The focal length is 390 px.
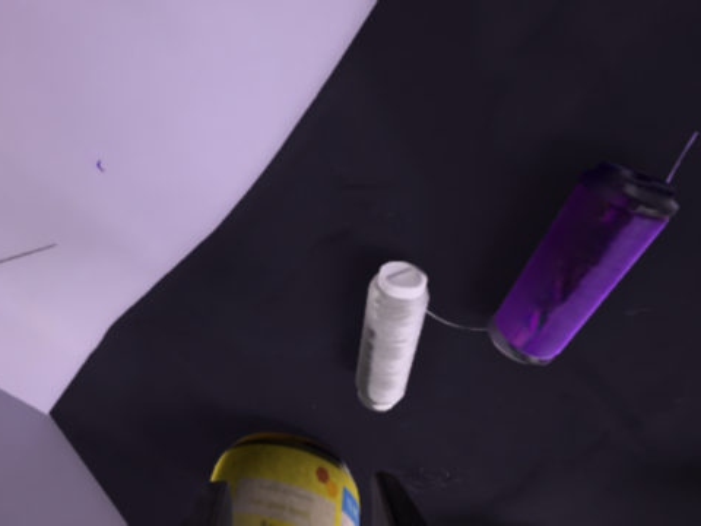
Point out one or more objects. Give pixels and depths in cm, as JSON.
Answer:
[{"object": "white thread spool", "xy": [393, 342], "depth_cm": 12.3}, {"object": "purple thread spool", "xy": [595, 219], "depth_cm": 9.7}]

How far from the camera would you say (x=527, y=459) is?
0.180 meters

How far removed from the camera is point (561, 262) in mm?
105

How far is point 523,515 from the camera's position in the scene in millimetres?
205

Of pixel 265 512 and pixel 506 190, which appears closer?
pixel 506 190

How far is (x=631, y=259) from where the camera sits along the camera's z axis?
0.328 ft

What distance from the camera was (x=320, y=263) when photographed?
0.131m

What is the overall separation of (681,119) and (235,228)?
0.121m

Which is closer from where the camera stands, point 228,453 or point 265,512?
point 265,512

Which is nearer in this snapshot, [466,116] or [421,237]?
[466,116]

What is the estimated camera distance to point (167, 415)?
19.3 centimetres

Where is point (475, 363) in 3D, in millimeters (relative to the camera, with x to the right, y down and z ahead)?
(45, 37, 150)

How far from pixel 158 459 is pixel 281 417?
100 millimetres

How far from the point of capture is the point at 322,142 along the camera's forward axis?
109 millimetres

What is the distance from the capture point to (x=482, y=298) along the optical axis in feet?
0.439

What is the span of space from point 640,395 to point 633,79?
0.112 meters

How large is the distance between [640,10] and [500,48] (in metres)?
0.027

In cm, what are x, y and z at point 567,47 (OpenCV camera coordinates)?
(4.8, -4.9, 9.3)
